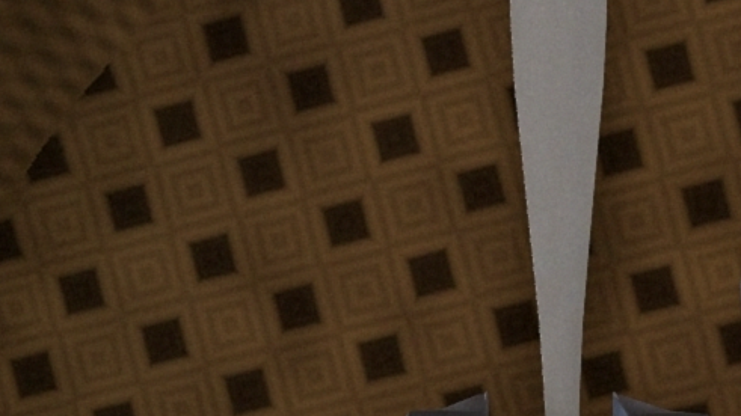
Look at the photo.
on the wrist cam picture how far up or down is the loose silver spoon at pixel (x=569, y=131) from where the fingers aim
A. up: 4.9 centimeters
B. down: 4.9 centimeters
A.
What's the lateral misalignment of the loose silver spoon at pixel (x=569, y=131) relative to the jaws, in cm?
Right: 0.4 centimeters
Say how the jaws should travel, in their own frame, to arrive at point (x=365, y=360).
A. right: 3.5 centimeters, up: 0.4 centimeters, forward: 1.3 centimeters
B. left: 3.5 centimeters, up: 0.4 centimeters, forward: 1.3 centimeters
B.
